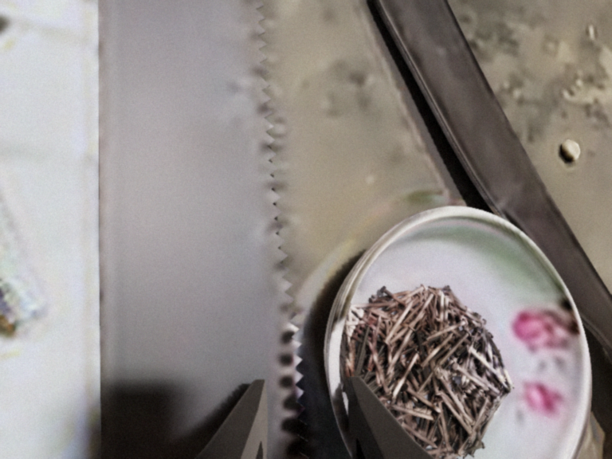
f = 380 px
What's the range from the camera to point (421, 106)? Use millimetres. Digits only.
166

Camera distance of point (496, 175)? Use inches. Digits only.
6.3

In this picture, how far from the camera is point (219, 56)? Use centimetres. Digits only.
13.0

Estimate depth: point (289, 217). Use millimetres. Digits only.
139

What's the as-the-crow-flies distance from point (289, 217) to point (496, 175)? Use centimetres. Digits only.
9.2

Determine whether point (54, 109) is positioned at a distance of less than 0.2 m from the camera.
Yes

